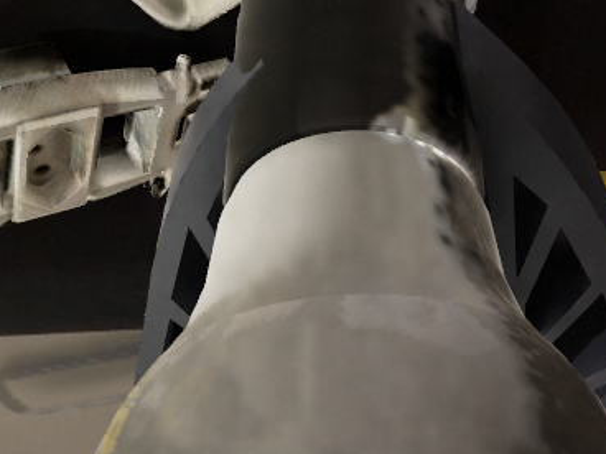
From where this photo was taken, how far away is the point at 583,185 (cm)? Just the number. 15.2
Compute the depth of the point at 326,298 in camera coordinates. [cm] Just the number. 10.9
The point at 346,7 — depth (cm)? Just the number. 14.6
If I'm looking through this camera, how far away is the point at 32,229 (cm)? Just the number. 41.2
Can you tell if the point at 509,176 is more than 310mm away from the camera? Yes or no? no
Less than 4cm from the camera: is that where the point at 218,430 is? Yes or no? no
